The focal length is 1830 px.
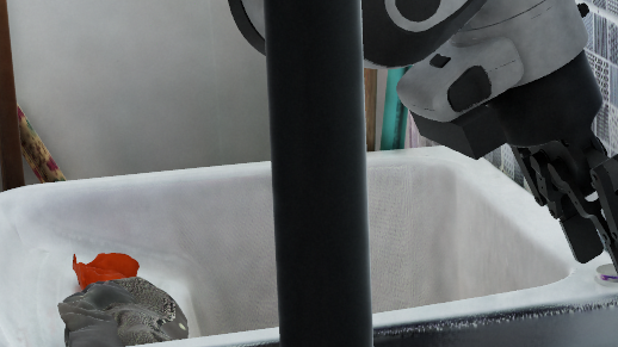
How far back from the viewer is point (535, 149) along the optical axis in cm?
127.6

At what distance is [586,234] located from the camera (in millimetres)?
1310

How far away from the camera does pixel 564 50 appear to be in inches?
46.89

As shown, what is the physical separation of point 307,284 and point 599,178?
0.607m

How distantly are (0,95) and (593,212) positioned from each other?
759 millimetres

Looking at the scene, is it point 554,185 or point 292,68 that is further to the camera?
point 554,185

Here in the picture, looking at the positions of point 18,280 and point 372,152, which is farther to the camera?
point 372,152

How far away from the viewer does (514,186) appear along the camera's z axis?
5.159 feet

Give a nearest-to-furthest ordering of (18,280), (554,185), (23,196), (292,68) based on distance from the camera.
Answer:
1. (292,68)
2. (554,185)
3. (18,280)
4. (23,196)

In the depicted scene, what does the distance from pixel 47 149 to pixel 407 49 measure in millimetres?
796

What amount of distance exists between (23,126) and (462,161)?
0.454m

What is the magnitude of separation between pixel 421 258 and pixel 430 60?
514mm

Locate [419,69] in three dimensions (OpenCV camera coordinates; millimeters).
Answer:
(74, -69, 1221)

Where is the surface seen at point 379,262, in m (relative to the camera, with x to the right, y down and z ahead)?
(0.067, 0.084, 1.714)

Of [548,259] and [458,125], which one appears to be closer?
[458,125]

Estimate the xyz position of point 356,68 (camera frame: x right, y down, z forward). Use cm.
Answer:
(1.6, -3.5, 60.5)

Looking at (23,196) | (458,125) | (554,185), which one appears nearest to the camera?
(458,125)

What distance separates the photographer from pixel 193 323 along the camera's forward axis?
1655 mm

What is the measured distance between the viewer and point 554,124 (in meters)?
1.209

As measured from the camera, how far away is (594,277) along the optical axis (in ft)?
4.280

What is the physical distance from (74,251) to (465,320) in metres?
0.536

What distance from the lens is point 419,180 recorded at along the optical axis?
169.8 cm

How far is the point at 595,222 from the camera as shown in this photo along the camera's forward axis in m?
1.238
